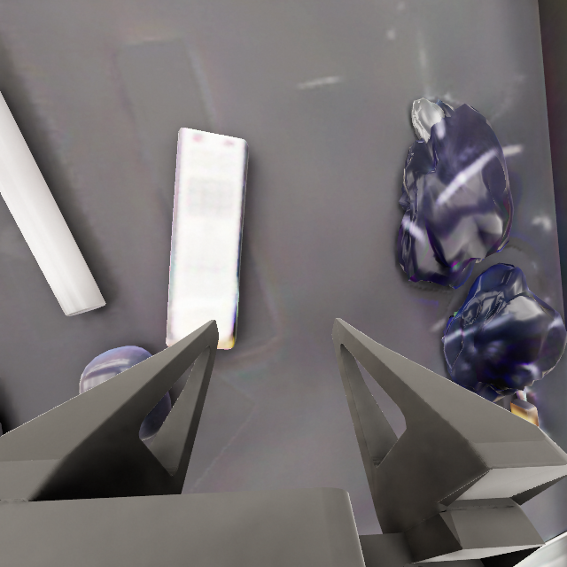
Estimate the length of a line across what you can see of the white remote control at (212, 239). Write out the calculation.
True span ≈ 5.3 cm
Opposite edges: (172, 237), (241, 241)
Span in pixels = √((241 - 172)² + (241 - 237)²) = 69 px
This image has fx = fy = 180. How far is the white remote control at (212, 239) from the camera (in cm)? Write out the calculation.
Distance from the camera = focal length · true span / span in pixels = 180 · 5.3 / 69 = 13.8 cm
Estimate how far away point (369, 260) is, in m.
0.186
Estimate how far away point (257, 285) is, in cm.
17.1
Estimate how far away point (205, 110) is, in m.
0.155
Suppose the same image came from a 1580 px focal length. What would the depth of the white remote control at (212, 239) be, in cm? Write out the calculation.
Distance from the camera = focal length · true span / span in pixels = 1580 · 5.3 / 69 = 121.4 cm
